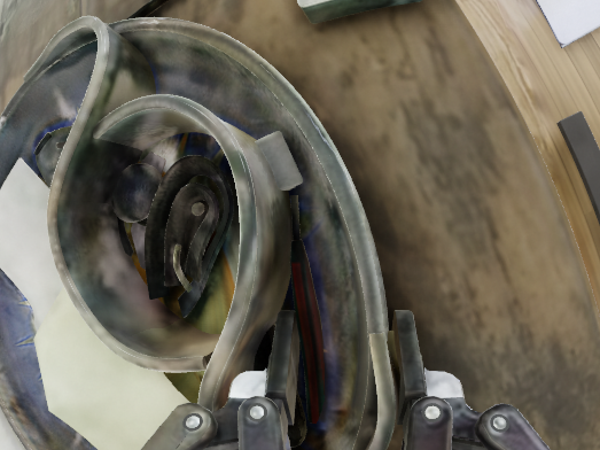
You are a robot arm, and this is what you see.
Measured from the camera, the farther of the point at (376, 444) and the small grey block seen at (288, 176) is the small grey block seen at (288, 176).
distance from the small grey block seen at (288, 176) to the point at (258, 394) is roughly 7.2 centimetres
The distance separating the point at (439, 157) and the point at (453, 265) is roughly 4.4 centimetres.
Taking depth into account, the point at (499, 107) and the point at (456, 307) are 8.4 centimetres apart.
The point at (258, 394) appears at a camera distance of 10.5 centimetres.
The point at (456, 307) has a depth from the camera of 13.7 centimetres.
